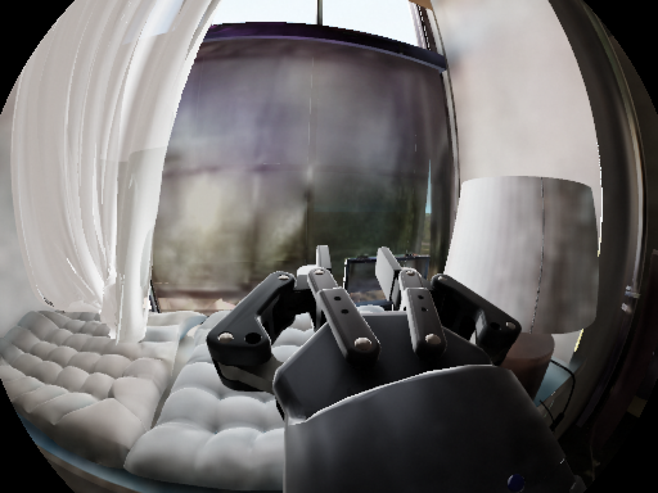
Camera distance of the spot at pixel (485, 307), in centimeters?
Depth: 10.1 cm.

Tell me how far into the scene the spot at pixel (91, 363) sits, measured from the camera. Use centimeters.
24.5 cm from the camera.

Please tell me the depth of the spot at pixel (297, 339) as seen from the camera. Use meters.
I'd estimate 0.431 m.

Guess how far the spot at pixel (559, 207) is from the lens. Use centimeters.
I'd estimate 17.4 cm.

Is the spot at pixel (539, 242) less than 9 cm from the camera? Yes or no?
no

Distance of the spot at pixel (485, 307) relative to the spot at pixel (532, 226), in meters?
The distance is about 0.171 m.

